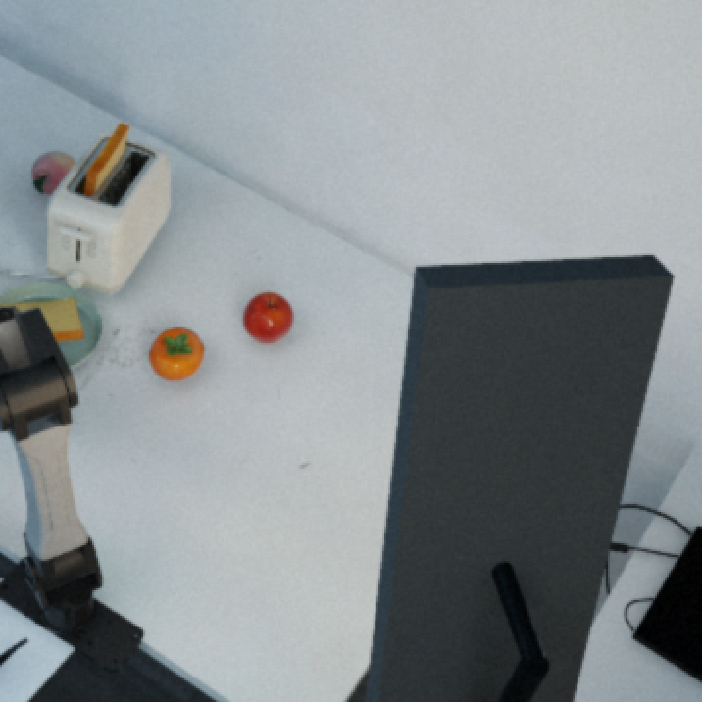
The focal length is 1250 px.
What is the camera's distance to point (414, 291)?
87.9cm

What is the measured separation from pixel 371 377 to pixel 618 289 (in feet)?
3.572

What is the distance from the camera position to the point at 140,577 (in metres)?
1.670

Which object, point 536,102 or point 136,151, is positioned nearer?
point 536,102

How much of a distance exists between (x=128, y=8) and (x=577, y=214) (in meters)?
0.839

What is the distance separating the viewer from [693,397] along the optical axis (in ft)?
6.405

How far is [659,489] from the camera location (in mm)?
2116

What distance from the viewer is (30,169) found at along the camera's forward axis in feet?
7.055

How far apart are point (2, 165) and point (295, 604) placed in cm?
96.7

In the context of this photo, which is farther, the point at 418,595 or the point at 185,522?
the point at 185,522

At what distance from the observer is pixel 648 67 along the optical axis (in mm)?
1649

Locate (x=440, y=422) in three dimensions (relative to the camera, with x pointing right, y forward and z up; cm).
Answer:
(6.4, 90.9, -5.2)

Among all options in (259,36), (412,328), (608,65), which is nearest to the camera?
(412,328)

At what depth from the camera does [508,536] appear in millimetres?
984

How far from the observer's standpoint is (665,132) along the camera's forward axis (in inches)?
66.67

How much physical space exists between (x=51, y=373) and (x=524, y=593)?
616 mm

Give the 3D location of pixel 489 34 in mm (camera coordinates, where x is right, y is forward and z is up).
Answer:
(191, 1748, 439)
